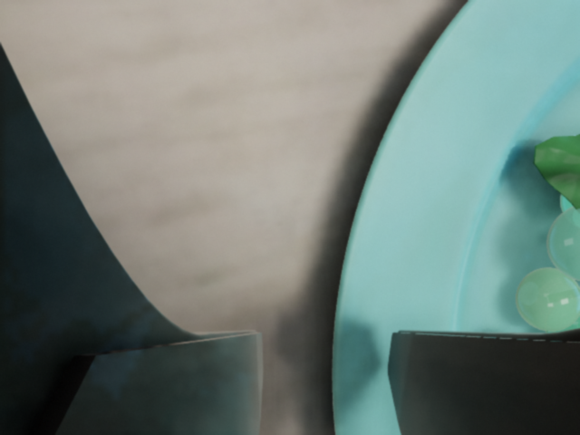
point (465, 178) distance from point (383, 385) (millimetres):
52
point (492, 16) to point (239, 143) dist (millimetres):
65
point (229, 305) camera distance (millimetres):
124
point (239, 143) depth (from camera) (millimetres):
121
